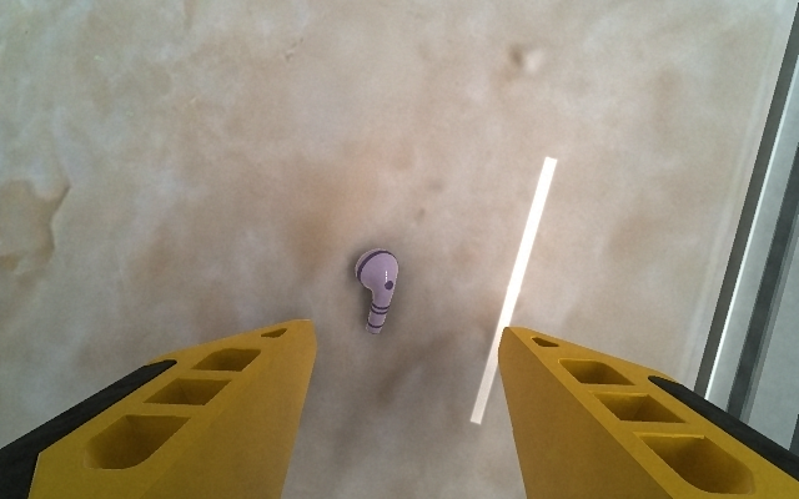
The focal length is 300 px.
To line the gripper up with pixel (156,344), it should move 10.0 centimetres left and 2.2 centimetres down.
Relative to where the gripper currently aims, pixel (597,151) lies 7.8 centimetres right and 4.5 centimetres up.
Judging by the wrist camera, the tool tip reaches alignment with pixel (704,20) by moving up.
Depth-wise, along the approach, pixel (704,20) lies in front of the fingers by 9.3 centimetres.
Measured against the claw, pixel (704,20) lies right.
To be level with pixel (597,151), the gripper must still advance 6.2 centimetres.
